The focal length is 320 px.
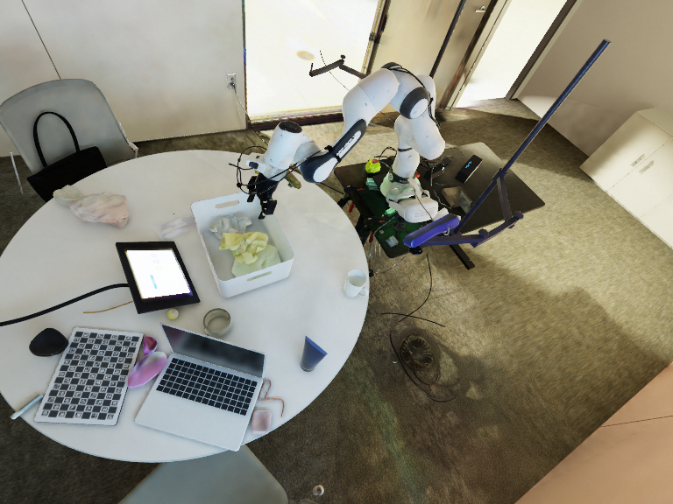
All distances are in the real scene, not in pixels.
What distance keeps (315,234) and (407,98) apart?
2.288 feet

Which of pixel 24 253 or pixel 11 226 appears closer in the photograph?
pixel 24 253

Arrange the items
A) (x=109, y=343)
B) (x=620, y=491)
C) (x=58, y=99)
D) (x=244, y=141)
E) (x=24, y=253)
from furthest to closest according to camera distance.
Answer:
1. (x=244, y=141)
2. (x=58, y=99)
3. (x=620, y=491)
4. (x=24, y=253)
5. (x=109, y=343)

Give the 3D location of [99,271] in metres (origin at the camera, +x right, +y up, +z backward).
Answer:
(-0.876, -0.073, -1.187)

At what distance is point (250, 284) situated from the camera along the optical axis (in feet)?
3.966

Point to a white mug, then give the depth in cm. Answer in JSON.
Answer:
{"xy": [350, 286], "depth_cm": 125.6}

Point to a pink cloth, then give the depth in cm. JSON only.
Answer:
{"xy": [103, 202], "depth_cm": 126.0}

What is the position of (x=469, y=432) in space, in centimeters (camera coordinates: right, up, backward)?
(75.0, -102.2, -181.4)

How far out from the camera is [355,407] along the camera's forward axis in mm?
1772

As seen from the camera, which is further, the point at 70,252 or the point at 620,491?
the point at 620,491

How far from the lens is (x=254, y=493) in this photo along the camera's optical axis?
1.114 meters

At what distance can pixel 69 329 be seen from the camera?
105.7cm

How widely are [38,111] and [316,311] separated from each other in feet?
4.916

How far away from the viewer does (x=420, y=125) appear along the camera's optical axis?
49.04 inches

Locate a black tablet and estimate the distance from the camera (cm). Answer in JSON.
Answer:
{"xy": [142, 264], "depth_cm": 114.9}

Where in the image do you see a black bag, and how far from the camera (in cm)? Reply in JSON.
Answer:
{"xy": [68, 166], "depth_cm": 153.7}

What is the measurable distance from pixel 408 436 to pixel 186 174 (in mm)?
1778

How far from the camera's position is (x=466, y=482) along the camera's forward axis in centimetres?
167.0

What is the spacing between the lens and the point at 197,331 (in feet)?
3.721

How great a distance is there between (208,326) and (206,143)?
2.087 m

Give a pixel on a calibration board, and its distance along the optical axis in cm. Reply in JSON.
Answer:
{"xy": [114, 354], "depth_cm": 103.4}

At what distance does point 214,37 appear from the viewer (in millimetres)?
2254

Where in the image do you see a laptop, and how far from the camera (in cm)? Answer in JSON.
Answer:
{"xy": [178, 403], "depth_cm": 98.6}
